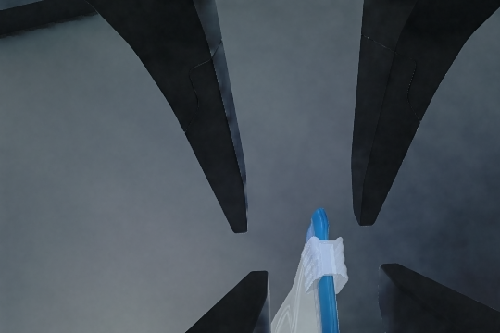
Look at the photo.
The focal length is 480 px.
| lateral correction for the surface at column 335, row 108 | Right: 4 cm |
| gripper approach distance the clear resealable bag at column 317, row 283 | 2 cm |
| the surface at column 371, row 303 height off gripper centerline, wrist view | Down: 9 cm |
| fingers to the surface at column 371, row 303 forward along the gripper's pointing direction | 15 cm |
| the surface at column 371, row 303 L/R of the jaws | Right |
